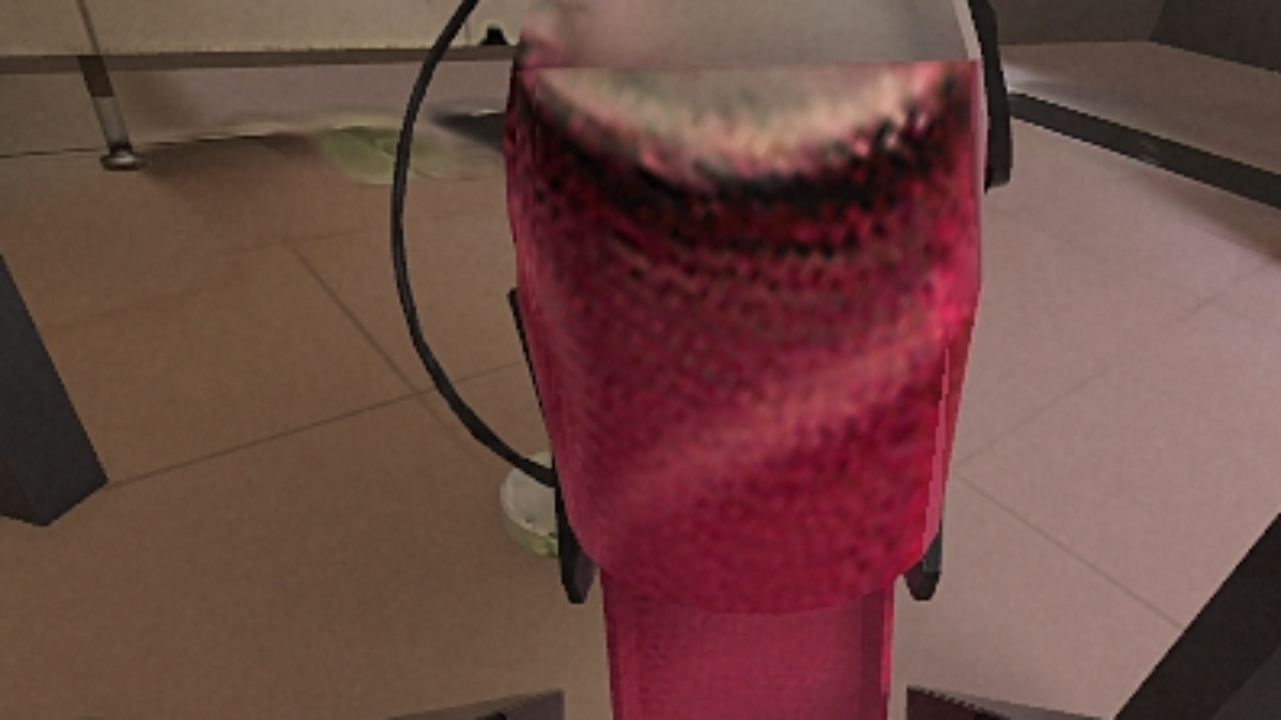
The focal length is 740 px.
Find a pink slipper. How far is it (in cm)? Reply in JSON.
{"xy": [714, 427], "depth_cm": 12.5}
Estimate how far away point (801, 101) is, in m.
0.116
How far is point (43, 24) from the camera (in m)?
0.696
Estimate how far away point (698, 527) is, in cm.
13.0
